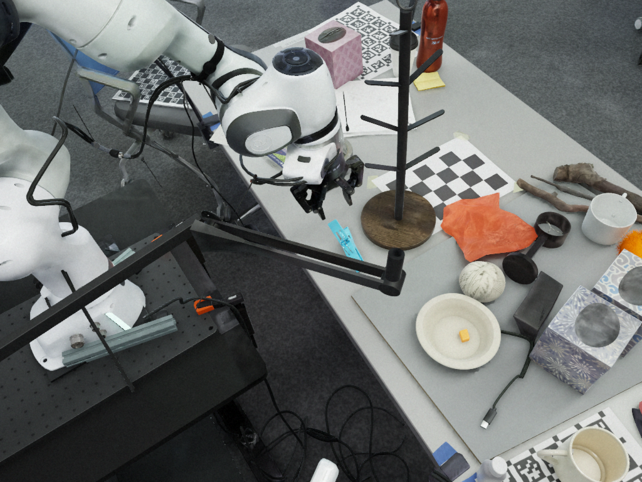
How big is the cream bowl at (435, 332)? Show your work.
Physical span ≈ 15.8 cm
Edge pixels: (418, 311), (497, 351)
Apparent span = sqrt((497 - 418)^2 + (351 - 311)^2) = 89 px
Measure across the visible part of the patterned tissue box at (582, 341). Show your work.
Physical span ≈ 16.6 cm
Edge pixels: (558, 378), (609, 302)
Apparent span = sqrt((609 - 558)^2 + (378 - 302)^2) = 92 px
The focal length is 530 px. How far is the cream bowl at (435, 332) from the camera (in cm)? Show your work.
Depth = focal length * physical span / apparent span = 530 * 15.8 / 89 = 94.1 cm
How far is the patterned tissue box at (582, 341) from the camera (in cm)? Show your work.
Depth = focal length * physical span / apparent span = 530 * 16.6 / 92 = 95.6 cm
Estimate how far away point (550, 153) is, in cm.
131.3
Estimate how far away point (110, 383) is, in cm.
97.5
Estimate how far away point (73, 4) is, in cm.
55.7
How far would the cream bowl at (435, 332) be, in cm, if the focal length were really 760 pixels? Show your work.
Depth = focal length * physical span / apparent span = 760 * 15.8 / 89 = 134.9 cm
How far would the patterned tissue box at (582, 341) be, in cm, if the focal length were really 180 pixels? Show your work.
Depth = focal length * physical span / apparent span = 180 * 16.6 / 92 = 32.5 cm
